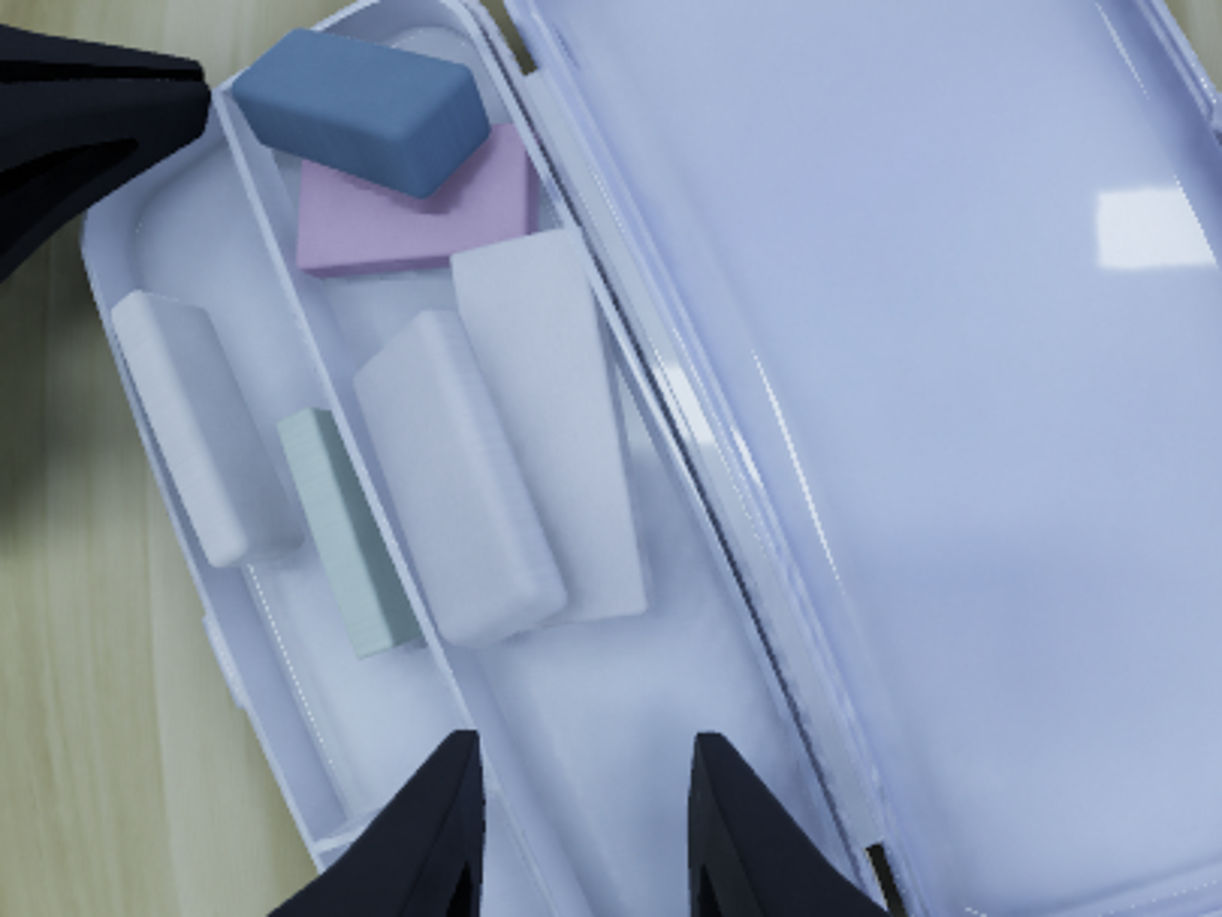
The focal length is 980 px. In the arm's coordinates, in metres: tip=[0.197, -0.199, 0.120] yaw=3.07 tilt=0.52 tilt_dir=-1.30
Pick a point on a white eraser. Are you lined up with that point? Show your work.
White eraser: pixel (191, 375)
Going straight down, the gripper lands at: (649, 684)
Gap right in the picture ≈ -0.078 m
Gap up in the picture ≈ 0.054 m
Picture right, in the arm's axes = (cos(yaw), sin(yaw)) = (cos(3.07), sin(3.07)) = (-0.997, 0.072)
Picture up, in the arm's axes = (-sin(yaw), cos(yaw)) = (-0.072, -0.997)
Move = gap right × picture right + gap up × picture up = -0.078 × (-0.997, 0.072) + 0.054 × (-0.072, -0.997) = (0.074, -0.059) m
New position = tip + move = (0.197, -0.199) + (0.074, -0.059) = (0.271, -0.258) m
Length of the move = √(0.074² + (-0.059)²) = 0.095 m
Lined up (within 0.02 m)? 0.095 ≥ 0.02, so no
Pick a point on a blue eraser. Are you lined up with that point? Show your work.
Blue eraser: pixel (330, 122)
Going straight down, the gripper lands at: (649, 684)
Gap right in the picture ≈ -0.047 m
Gap up in the picture ≈ 0.092 m
Picture right, in the arm's axes = (cos(yaw), sin(yaw)) = (cos(3.07), sin(3.07)) = (-0.997, 0.072)
Picture up, in the arm's axes = (-sin(yaw), cos(yaw)) = (-0.072, -0.997)
Move = gap right × picture right + gap up × picture up = -0.047 × (-0.997, 0.072) + 0.092 × (-0.072, -0.997) = (0.040, -0.095) m
New position = tip + move = (0.197, -0.199) + (0.040, -0.095) = (0.237, -0.294) m
Length of the move = √(0.040² + (-0.095)²) = 0.103 m
Lined up (within 0.02 m)? 0.103 ≥ 0.02, so no
